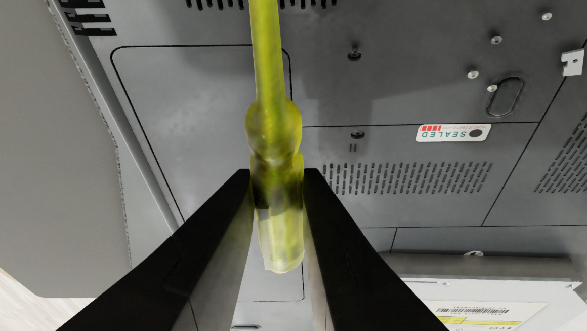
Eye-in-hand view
How far left/right must the TCP travel to sit in line with the small silver bracket located at (567,57) (inches)?
right by 3 inches
